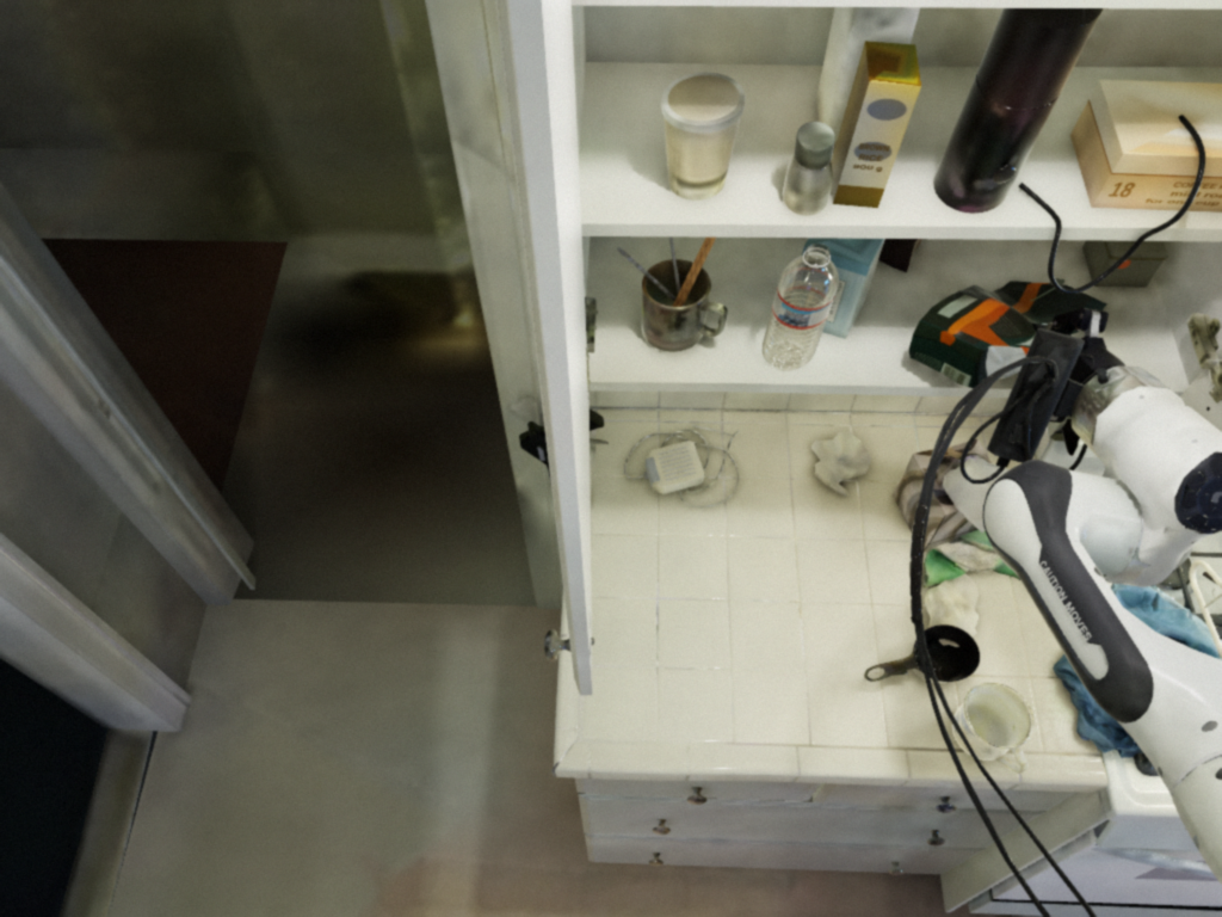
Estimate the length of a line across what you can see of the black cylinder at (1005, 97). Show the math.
Real size ≈ 7.6 cm
Edge pixels: (973, 81), (1047, 118)
Apparent size = √((1047 − 973)² + (118 − 81)²) = 83 px
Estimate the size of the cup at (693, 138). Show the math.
Real size ≈ 12.0 cm
Edge pixels: (678, 195), (711, 73)
Apparent size = √((711 − 678)² + (195 − 73)²) = 126 px
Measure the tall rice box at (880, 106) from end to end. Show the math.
Real size ≈ 15.8 cm
Edge pixels: (852, 205), (899, 43)
Apparent size = √((899 − 852)² + (205 − 43)²) = 169 px
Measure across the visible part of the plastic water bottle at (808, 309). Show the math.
Real size ≈ 6.3 cm
Edge pixels: (774, 298), (828, 316)
Apparent size = √((828 − 774)² + (316 − 298)²) = 57 px
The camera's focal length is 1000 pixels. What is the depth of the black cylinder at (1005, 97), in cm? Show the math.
Depth = focal length × real size ÷ apparent size = 1000 × 7.6 ÷ 83 = 91.6 cm
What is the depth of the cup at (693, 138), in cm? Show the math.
Depth = focal length × real size ÷ apparent size = 1000 × 12.0 ÷ 126 = 95.2 cm
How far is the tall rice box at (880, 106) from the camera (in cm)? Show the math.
Depth = focal length × real size ÷ apparent size = 1000 × 15.8 ÷ 169 = 93.5 cm
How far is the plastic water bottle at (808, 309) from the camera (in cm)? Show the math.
Depth = focal length × real size ÷ apparent size = 1000 × 6.3 ÷ 57 = 110.5 cm
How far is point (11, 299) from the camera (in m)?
1.62
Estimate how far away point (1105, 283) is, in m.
1.26
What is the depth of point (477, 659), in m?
2.47
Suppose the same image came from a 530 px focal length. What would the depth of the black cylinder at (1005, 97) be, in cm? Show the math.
Depth = focal length × real size ÷ apparent size = 530 × 7.6 ÷ 83 = 48.5 cm
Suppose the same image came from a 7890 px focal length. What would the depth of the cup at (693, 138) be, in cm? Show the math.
Depth = focal length × real size ÷ apparent size = 7890 × 12.0 ÷ 126 = 751.4 cm
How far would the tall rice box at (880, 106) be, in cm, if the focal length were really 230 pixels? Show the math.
Depth = focal length × real size ÷ apparent size = 230 × 15.8 ÷ 169 = 21.5 cm
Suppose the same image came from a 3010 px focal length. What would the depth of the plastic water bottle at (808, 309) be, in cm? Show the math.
Depth = focal length × real size ÷ apparent size = 3010 × 6.3 ÷ 57 = 332.7 cm
